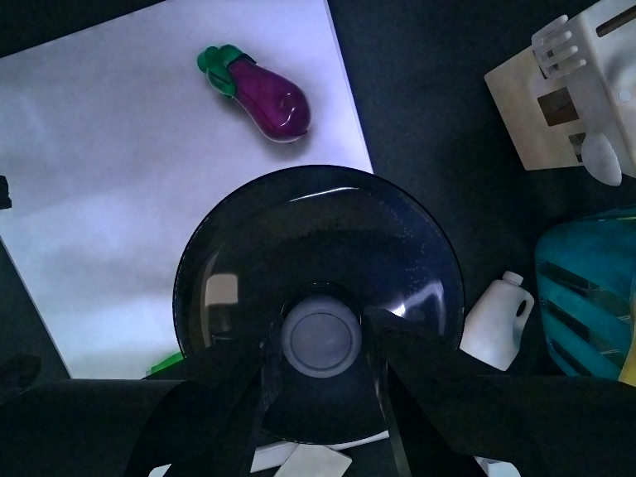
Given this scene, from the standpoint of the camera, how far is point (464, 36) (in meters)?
0.204

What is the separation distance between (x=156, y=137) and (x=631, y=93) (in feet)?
0.825

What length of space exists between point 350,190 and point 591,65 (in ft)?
0.356

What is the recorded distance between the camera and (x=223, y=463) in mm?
66

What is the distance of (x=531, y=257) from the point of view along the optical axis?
0.231 meters

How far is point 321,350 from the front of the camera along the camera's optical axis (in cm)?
9.6

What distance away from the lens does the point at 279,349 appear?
96mm

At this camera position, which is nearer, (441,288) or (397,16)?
(441,288)

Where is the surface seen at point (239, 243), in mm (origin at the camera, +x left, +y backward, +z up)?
(28, -107, -2)

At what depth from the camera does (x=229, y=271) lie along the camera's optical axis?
0.109 metres

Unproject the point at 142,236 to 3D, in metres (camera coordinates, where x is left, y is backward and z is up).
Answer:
(0.130, -0.220, 0.002)

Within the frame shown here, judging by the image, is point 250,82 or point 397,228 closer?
point 397,228

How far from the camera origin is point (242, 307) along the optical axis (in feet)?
0.363

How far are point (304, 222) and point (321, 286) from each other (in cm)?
2.4

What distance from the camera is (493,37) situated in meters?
0.204

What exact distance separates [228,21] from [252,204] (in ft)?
0.533

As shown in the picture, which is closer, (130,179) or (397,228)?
(397,228)
